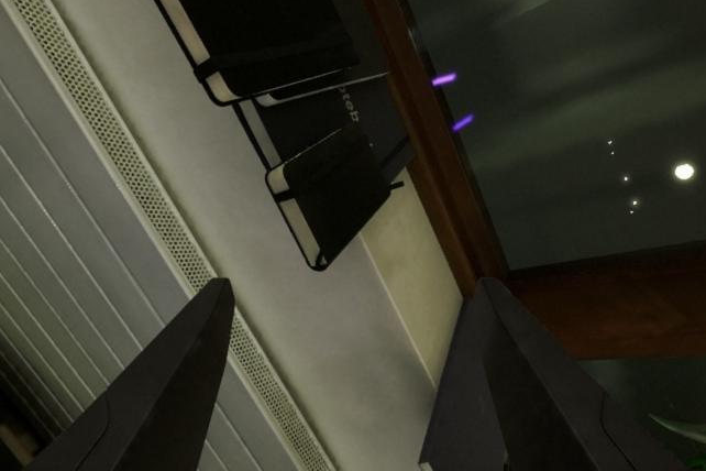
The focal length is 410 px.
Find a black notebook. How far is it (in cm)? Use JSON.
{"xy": [348, 196], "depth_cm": 27.7}
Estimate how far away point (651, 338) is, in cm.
38.6
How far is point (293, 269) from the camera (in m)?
0.396
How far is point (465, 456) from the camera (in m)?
0.371
